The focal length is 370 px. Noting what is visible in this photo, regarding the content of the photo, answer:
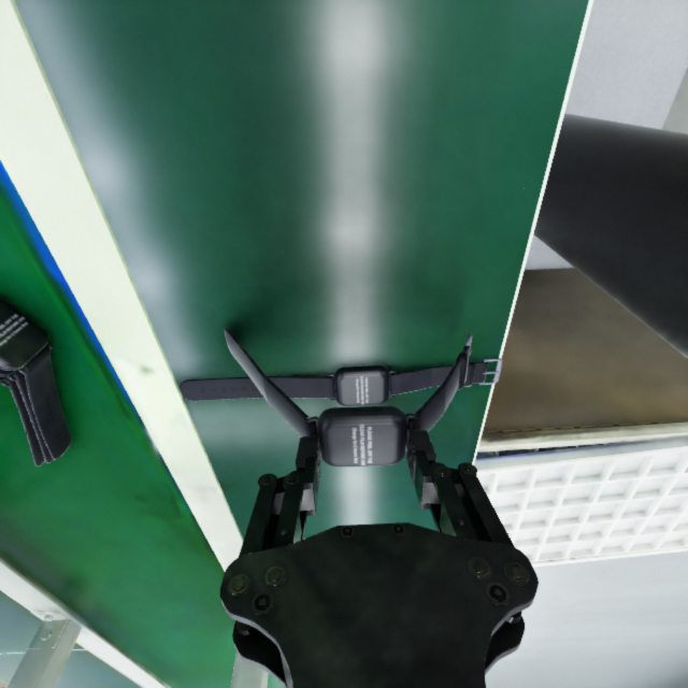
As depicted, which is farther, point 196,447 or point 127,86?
point 196,447

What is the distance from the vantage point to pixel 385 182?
202mm

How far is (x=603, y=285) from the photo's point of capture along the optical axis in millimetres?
312

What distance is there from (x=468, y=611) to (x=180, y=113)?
0.23 metres

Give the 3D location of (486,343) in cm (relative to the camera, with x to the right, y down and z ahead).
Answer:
(10.4, 0.0, 27.0)

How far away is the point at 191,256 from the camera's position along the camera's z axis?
225 millimetres

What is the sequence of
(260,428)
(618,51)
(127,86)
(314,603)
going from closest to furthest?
1. (314,603)
2. (127,86)
3. (260,428)
4. (618,51)

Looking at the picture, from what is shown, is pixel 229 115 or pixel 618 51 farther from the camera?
pixel 618 51

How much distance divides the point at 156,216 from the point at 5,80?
0.08 m

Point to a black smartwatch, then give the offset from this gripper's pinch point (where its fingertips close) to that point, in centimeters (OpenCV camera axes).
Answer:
[341, 440], offset (-1.0, -0.3, -0.3)

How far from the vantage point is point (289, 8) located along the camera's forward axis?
0.16 metres

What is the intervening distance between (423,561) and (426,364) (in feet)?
0.60

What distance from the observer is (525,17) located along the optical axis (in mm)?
163

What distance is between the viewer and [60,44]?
165mm

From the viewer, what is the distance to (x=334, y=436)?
0.558 ft

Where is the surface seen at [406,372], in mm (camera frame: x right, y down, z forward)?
(47, 22, 278)

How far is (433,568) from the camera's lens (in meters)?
0.11

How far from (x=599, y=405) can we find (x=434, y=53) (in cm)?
59.6
